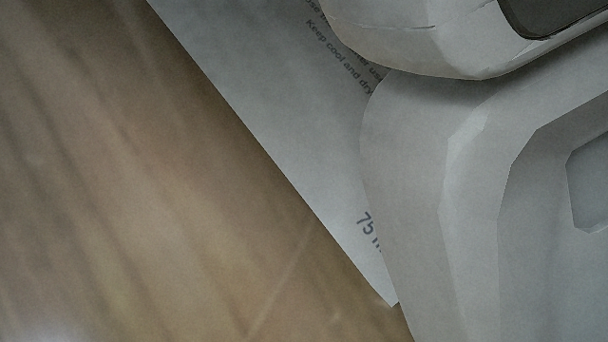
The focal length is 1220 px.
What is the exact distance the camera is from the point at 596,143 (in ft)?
0.70

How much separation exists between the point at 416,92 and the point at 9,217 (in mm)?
138

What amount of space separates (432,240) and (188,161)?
0.402 feet

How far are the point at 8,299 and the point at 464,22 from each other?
16.5cm

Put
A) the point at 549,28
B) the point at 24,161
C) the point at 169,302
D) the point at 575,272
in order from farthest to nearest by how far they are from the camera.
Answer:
the point at 24,161
the point at 169,302
the point at 575,272
the point at 549,28

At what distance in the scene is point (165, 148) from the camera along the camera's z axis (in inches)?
12.69

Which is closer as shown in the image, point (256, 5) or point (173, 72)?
point (256, 5)

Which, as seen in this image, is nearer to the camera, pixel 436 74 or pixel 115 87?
pixel 436 74

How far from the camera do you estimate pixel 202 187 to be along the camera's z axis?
0.32 metres

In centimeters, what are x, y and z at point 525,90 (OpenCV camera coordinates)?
(3.6, -1.3, 19.8)

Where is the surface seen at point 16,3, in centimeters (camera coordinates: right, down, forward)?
(-8.1, -4.8, 34.7)

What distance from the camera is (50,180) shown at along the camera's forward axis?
321mm

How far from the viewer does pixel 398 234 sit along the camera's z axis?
22.8cm

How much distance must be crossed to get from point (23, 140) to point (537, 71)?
0.561 feet

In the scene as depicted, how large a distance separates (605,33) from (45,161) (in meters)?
0.17

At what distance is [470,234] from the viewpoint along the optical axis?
203 millimetres

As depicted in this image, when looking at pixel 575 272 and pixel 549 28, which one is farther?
pixel 575 272

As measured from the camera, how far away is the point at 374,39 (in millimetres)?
211

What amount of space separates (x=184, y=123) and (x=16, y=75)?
5.0 cm

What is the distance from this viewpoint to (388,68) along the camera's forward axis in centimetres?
31.0

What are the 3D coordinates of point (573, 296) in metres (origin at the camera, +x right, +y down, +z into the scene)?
(0.047, 0.022, 0.216)

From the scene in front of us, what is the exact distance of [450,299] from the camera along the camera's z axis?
211 mm

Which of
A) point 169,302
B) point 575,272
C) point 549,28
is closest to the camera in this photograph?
point 549,28
